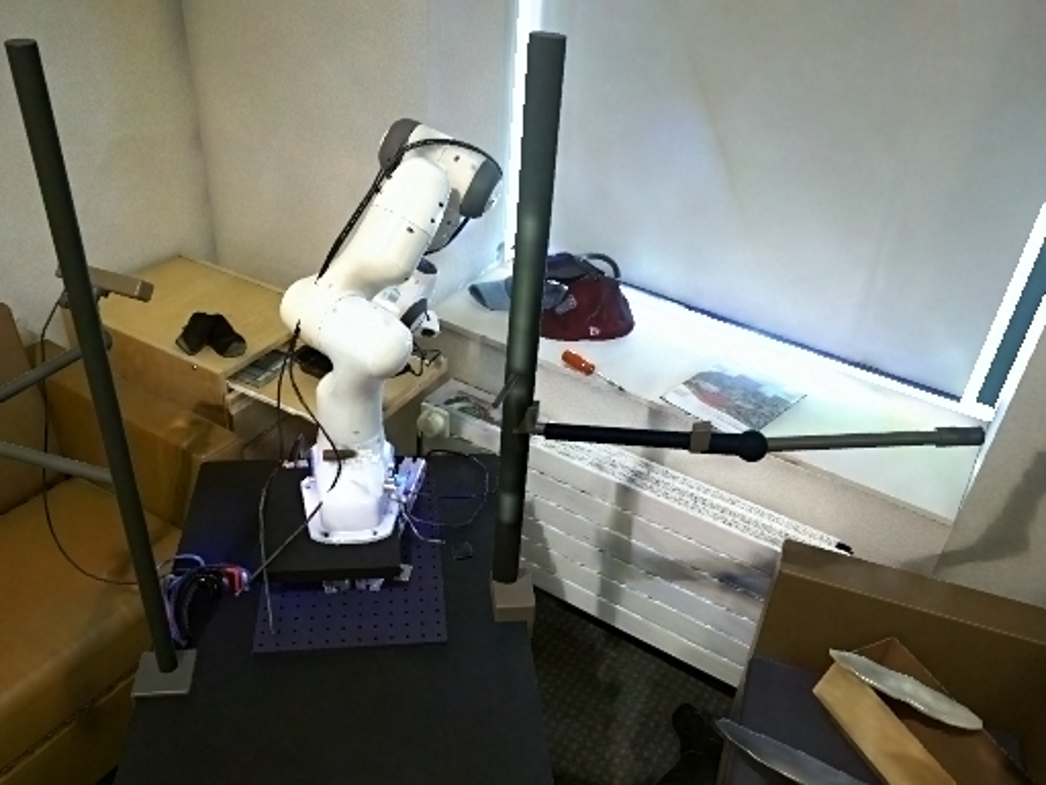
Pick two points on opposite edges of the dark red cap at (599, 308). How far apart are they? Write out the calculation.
Physical size ≈ 20.5 cm
Endpoints: (550, 308), (631, 308)
Size in the image = 631 − 550 = 81 px
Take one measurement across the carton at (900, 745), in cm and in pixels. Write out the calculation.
Physical size ≈ 20.0 cm
Endpoints: (872, 770), (954, 699)
Size in the image = √((954 − 872)² + (770 − 699)²) = 108 px
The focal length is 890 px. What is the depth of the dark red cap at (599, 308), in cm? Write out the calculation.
Depth = focal length × physical size / size in the image = 890 × 20.5 / 81 = 225.2 cm
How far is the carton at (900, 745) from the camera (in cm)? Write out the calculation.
Depth = focal length × physical size / size in the image = 890 × 20.0 / 108 = 164.8 cm
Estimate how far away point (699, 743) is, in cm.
211.1
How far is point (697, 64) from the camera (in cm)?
200.4
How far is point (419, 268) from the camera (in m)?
1.828
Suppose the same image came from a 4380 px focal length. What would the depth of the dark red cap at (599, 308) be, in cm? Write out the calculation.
Depth = focal length × physical size / size in the image = 4380 × 20.5 / 81 = 1108.5 cm
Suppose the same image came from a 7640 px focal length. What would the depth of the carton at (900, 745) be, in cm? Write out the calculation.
Depth = focal length × physical size / size in the image = 7640 × 20.0 / 108 = 1414.8 cm
